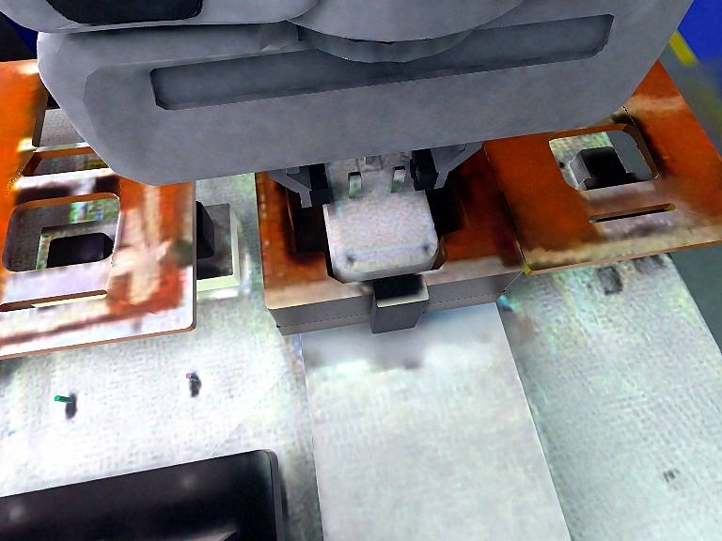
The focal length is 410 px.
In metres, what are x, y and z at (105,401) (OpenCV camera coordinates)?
(-0.147, 0.075, 0.235)

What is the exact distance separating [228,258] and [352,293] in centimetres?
9.8

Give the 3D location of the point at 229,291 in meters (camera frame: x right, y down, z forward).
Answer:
(-0.084, 0.014, 0.263)

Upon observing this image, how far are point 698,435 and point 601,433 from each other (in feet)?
0.184

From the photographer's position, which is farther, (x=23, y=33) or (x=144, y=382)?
(x=23, y=33)

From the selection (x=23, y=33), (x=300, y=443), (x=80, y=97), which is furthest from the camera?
(x=23, y=33)

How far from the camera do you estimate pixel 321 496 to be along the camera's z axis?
0.678 ft

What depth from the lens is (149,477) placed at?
200 millimetres

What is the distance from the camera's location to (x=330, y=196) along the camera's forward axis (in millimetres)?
215

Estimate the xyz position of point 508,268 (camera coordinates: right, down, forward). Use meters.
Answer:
(0.073, -0.001, 0.202)

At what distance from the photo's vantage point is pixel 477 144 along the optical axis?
18.2 cm

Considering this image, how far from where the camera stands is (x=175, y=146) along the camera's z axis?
14.0cm

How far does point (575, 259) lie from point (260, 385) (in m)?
0.187

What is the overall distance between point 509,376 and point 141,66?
0.221m

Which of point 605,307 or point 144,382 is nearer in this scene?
point 144,382

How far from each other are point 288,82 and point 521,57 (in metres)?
0.077

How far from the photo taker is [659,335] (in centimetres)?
25.8

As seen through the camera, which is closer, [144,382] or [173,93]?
[173,93]

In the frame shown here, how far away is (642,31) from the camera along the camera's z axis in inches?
5.11

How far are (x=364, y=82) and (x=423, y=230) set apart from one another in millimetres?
92

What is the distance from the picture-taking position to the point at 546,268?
20.7cm

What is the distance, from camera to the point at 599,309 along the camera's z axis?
0.264m

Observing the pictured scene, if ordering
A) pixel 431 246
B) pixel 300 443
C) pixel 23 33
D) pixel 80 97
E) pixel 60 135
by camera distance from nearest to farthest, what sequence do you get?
pixel 80 97, pixel 431 246, pixel 300 443, pixel 60 135, pixel 23 33
